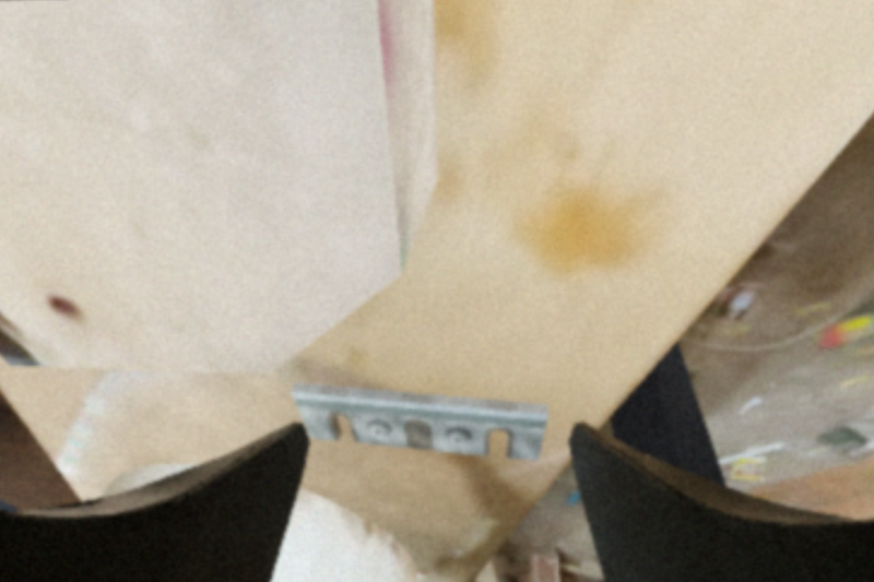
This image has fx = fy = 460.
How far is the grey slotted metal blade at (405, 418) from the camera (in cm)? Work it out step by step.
Real span ≈ 8.4 cm
Edge pixels: (298, 408), (543, 432)
Span in the image = √((543 − 298)² + (432 − 408)²) = 246 px
Distance = focal length × real span / span in the image = 460 × 8.4 / 246 = 15.7 cm
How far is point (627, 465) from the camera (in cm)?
10.6
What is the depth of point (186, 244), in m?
0.075
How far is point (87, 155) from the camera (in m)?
0.066
